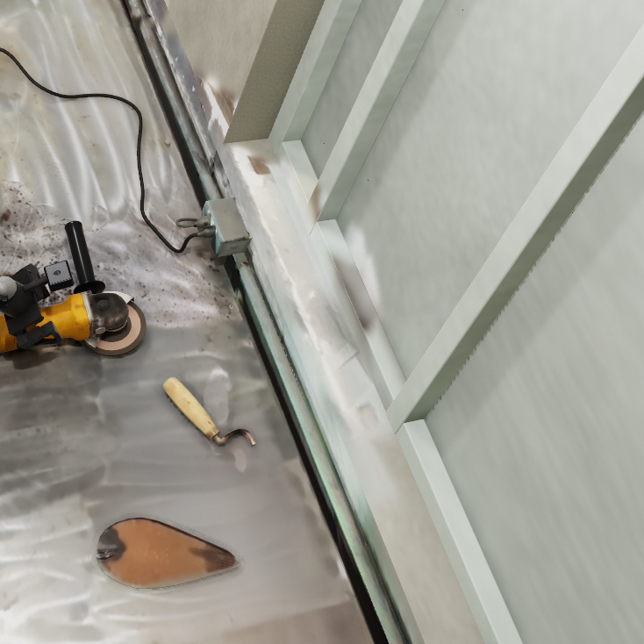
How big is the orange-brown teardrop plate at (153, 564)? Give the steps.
Physical size: about 22.7 cm
Edges: (96, 553), (231, 553)
Size in pixels = 231 - 96 = 135 px
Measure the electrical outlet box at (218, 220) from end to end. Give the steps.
Physical size: about 11.1 cm
Edges: (210, 200), (232, 254)
Size in pixels = sqrt((232 - 210)^2 + (254 - 200)^2) = 58 px
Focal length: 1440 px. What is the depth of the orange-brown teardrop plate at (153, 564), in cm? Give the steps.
Distance = focal length * physical size / size in pixels = 1440 * 22.7 / 135 = 242.1 cm
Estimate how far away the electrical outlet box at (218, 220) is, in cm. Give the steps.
Distance = focal length * physical size / size in pixels = 1440 * 11.1 / 58 = 275.6 cm
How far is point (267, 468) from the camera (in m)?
2.521
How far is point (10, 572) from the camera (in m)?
2.289
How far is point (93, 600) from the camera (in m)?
2.296
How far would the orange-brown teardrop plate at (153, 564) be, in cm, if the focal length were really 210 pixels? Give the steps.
Distance = focal length * physical size / size in pixels = 210 * 22.7 / 135 = 35.3 cm
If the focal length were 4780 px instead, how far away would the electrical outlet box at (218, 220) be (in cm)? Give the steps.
Distance = focal length * physical size / size in pixels = 4780 * 11.1 / 58 = 914.8 cm
